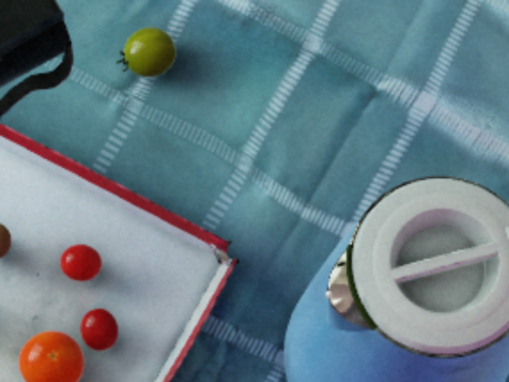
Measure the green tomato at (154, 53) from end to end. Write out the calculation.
Actual size ≈ 3.6 cm
Edges: (125, 44), (174, 60)
Size in the image = √((174 - 125)² + (60 - 44)²) = 52 px
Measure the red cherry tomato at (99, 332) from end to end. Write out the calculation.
Actual size ≈ 2.9 cm
Edges: (99, 309), (99, 351)
Size in the image = 351 - 309 = 42 px
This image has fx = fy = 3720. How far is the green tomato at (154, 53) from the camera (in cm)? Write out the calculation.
Depth = focal length × actual size / size in the image = 3720 × 3.6 / 52 = 257.5 cm
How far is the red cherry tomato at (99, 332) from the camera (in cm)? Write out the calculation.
Depth = focal length × actual size / size in the image = 3720 × 2.9 / 42 = 256.9 cm
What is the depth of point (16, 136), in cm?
254.6
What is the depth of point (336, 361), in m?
2.41
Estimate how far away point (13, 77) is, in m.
2.32
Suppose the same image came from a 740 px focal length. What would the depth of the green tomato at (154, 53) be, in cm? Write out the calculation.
Depth = focal length × actual size / size in the image = 740 × 3.6 / 52 = 51.2 cm
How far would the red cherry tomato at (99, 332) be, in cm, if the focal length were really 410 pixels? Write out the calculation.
Depth = focal length × actual size / size in the image = 410 × 2.9 / 42 = 28.3 cm
